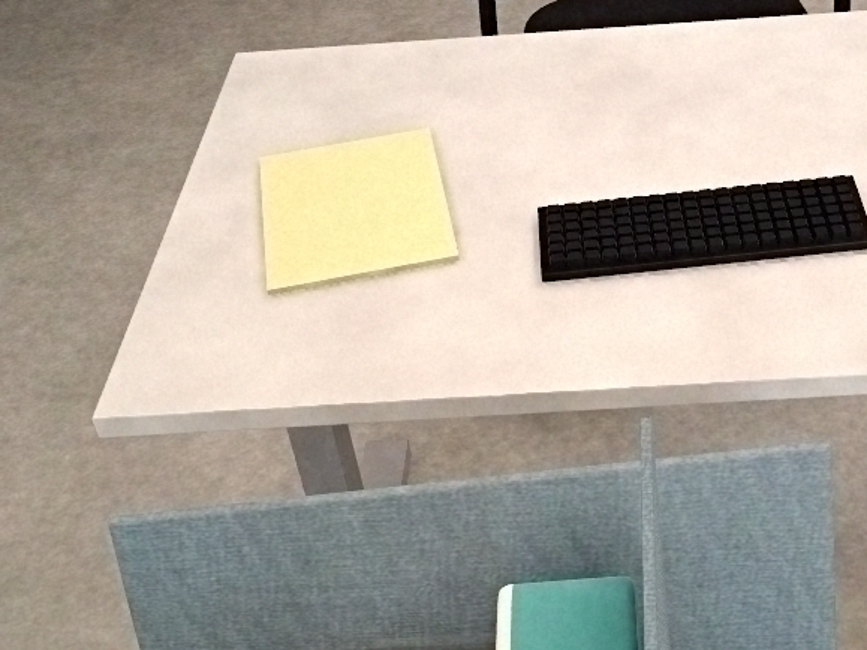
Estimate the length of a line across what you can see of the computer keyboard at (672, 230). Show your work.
Physical span ≈ 35.7 cm
Edge pixels: (539, 244), (865, 211)
Apparent span = √((865 - 539)² + (244 - 211)²) = 328 px
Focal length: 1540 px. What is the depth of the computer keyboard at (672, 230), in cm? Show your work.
Distance = focal length × physical span / apparent span = 1540 × 35.7 / 328 = 167.6 cm
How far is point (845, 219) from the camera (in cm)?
167.4
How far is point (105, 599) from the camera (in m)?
2.32
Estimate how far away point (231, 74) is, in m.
2.07
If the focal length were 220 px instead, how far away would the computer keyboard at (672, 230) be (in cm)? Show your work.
Distance = focal length × physical span / apparent span = 220 × 35.7 / 328 = 23.9 cm
